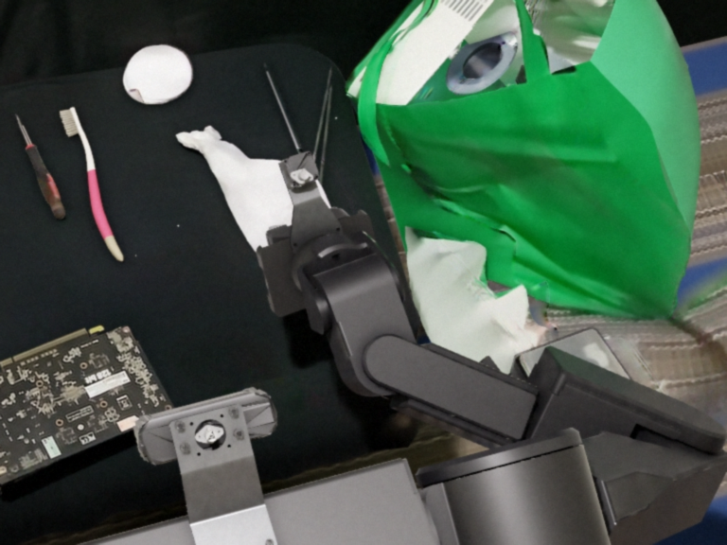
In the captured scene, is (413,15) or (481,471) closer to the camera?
(481,471)

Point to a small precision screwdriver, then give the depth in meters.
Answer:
[44, 179], 2.256 meters

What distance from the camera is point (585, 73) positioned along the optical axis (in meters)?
2.259

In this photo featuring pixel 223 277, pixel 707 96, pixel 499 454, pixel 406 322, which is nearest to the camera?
pixel 499 454

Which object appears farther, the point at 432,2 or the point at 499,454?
the point at 432,2

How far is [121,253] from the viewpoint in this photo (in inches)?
87.84

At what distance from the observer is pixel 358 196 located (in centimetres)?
228.4

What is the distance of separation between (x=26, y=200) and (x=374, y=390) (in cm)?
50.3

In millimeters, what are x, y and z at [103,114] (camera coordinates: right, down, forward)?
(-254, -155, 2309)

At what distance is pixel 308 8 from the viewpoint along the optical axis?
2372mm

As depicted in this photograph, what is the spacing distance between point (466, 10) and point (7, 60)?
451 millimetres

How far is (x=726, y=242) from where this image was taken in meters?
2.581

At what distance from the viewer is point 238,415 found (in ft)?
5.170

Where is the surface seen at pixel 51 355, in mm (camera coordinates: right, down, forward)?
(-284, 75, 2146)

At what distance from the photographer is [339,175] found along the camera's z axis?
2.293 m

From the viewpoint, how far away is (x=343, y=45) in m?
2.446

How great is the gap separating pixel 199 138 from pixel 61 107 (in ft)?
0.471

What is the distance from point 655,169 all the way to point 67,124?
1.912 ft
